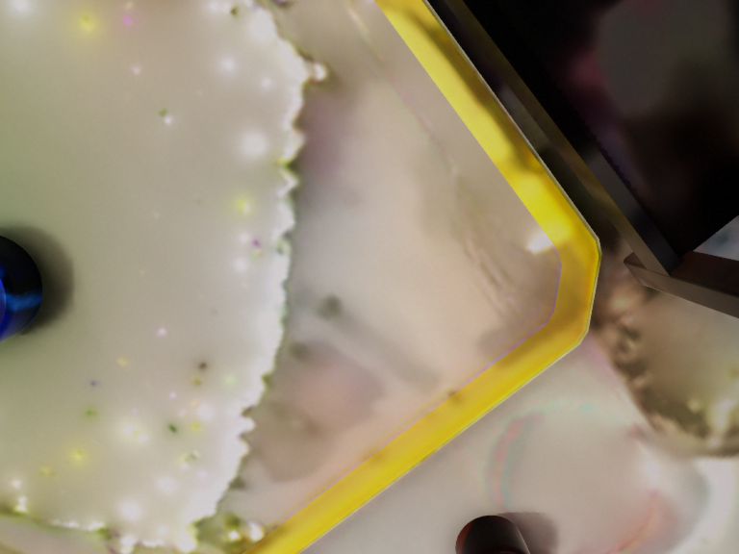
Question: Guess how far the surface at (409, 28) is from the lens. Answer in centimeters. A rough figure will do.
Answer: Estimated at 22 centimeters.

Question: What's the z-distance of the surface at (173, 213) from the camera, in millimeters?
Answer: The depth is 226 millimeters.

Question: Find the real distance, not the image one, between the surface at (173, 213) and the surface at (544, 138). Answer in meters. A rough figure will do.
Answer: 0.14 meters

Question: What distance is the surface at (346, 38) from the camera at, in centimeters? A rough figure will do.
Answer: Looks like 22 centimeters.

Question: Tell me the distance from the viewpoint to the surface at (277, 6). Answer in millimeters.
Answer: Its depth is about 217 millimeters.

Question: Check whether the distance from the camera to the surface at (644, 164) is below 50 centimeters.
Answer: yes

